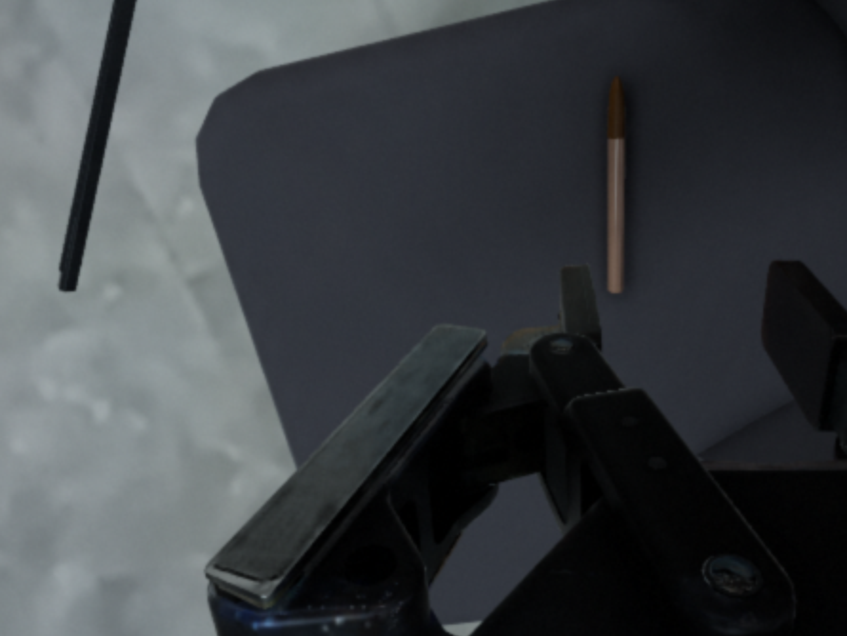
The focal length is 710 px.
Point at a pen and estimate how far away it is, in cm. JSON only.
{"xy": [617, 238], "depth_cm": 42.5}
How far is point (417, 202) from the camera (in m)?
0.439
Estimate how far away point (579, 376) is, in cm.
11.3
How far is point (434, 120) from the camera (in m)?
0.423
